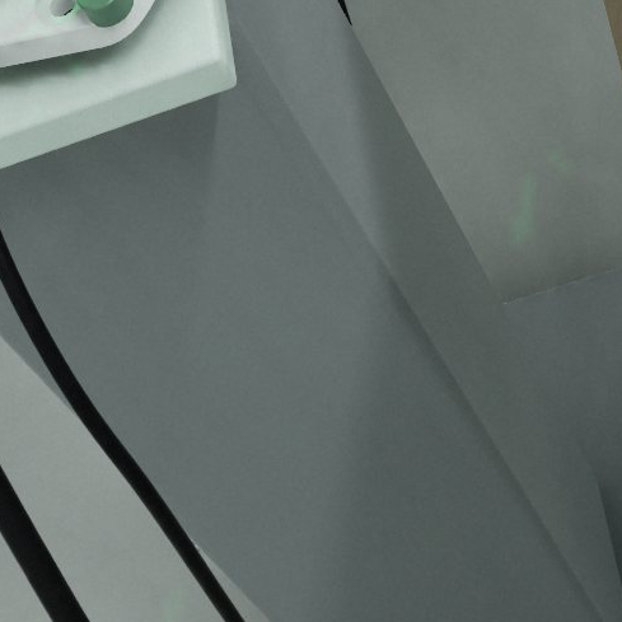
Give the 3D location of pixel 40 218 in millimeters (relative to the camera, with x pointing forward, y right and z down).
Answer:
(729, -91, -31)

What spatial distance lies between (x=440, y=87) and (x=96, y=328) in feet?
2.19

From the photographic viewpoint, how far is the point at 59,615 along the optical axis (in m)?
0.62

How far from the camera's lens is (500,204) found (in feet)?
4.45

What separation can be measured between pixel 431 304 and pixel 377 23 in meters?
0.63

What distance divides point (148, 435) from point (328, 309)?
0.10m

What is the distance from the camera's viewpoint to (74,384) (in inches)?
24.99

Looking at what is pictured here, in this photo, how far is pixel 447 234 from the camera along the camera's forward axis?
0.95 m

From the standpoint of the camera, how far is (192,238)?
0.75 meters

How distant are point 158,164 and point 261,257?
6.7 cm

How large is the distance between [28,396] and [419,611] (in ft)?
1.54

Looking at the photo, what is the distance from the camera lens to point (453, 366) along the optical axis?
86.4 centimetres

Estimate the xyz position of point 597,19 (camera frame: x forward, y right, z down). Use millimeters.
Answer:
(1401, 182, -186)

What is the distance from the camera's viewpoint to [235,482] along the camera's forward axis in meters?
0.89

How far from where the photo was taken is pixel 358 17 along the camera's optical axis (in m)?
1.47

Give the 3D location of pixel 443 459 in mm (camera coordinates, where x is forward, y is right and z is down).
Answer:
(901, 55, 62)

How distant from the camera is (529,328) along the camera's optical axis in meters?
1.28

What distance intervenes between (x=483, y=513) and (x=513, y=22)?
1.825 feet
